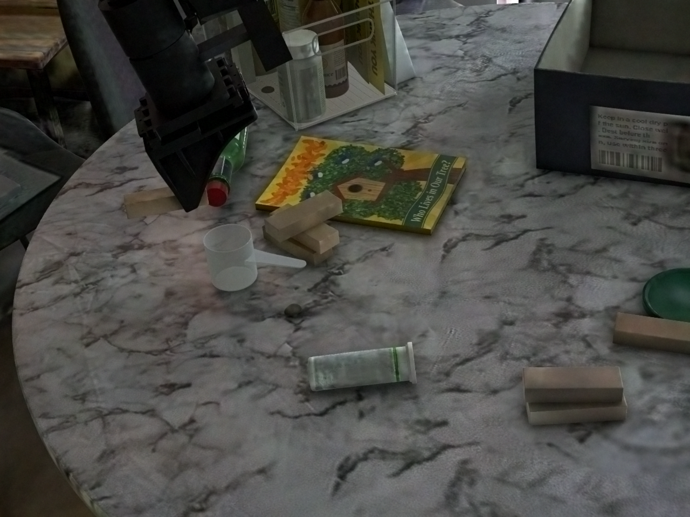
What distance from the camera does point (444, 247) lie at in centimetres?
102.7

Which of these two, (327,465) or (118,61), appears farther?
(118,61)

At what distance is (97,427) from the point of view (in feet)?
2.840

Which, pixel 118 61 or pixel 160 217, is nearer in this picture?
pixel 160 217

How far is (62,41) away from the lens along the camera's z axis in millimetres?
2259

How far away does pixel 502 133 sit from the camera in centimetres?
119.4

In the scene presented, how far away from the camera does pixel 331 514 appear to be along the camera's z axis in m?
0.773

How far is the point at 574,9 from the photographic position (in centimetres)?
120.4

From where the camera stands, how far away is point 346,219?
1070 millimetres

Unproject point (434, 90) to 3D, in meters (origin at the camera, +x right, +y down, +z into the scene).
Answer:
(0.110, -0.206, 1.290)

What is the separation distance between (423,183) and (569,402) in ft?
1.160

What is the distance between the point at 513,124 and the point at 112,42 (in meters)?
0.773

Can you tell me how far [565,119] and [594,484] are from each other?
0.434 meters

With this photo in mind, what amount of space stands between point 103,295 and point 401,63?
50.4 cm

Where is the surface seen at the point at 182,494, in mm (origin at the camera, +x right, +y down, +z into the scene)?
(-123, 179, 800)

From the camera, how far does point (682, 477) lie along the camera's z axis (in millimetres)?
774

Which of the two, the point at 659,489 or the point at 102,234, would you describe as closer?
the point at 659,489
